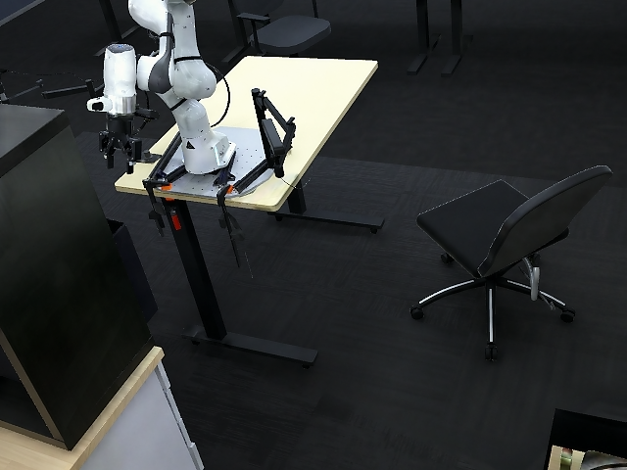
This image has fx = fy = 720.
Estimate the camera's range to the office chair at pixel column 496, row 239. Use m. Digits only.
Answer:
2.52
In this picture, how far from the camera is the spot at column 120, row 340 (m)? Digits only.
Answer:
1.95
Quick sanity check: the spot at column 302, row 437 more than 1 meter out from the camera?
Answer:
yes
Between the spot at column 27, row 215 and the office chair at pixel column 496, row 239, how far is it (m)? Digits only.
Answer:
1.57
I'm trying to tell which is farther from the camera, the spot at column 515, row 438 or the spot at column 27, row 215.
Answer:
spot at column 515, row 438
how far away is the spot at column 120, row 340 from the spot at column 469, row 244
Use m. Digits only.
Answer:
1.48
